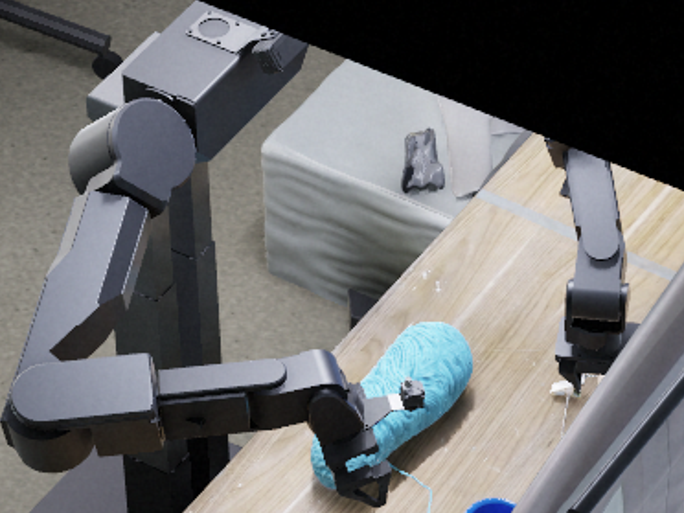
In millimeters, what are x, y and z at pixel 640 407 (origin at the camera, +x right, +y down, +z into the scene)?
(295, 149, 3423)

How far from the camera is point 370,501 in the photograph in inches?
161.96

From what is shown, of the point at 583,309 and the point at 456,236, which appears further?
the point at 456,236

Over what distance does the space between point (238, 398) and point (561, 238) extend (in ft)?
2.942

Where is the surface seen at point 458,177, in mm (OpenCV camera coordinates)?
(192, -130, 5698)

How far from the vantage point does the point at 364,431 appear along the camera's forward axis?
408.0cm

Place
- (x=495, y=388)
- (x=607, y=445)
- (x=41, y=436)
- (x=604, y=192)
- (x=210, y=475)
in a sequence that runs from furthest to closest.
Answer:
(x=210, y=475), (x=495, y=388), (x=604, y=192), (x=41, y=436), (x=607, y=445)

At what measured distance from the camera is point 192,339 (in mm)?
4753

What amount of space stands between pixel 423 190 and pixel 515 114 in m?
3.137

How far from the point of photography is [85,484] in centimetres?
527.8

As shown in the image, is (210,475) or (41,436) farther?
(210,475)

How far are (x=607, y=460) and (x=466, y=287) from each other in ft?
4.321

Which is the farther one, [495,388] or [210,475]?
[210,475]

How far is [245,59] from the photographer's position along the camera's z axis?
4268mm

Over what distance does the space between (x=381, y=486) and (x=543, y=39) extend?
62.36 inches

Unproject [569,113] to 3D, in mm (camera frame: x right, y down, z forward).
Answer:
(166, -105, 2532)

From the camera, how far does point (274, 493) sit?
4420mm

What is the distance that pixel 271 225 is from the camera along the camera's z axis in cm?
590.7

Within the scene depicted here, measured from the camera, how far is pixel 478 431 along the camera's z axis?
449.6 centimetres

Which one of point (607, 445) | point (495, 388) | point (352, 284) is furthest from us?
point (352, 284)

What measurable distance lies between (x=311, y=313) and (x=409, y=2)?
332.5 centimetres

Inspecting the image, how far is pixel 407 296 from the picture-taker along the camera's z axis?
4.684m

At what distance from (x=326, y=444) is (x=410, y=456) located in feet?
1.382
